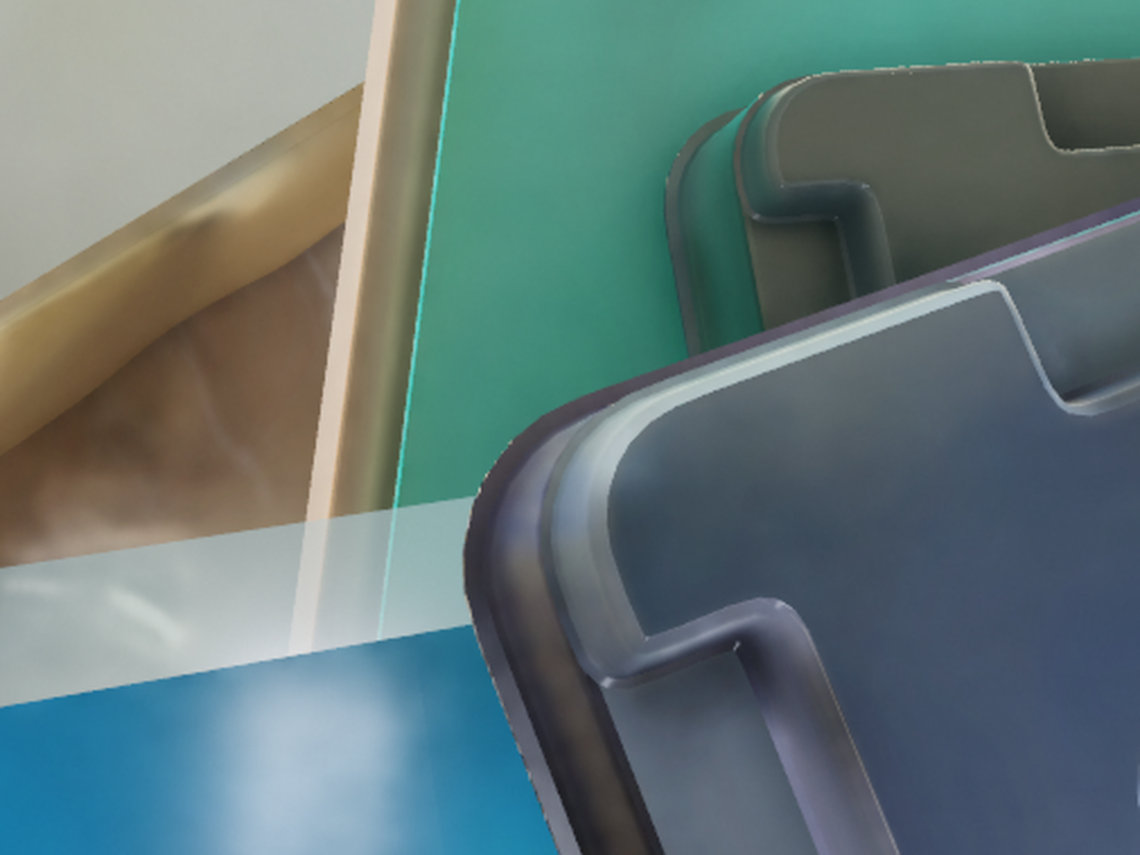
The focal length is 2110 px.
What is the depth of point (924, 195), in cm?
20.3
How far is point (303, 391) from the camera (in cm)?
75.0
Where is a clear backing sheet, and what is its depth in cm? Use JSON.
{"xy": [411, 549], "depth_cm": 19.5}
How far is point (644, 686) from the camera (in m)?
0.13
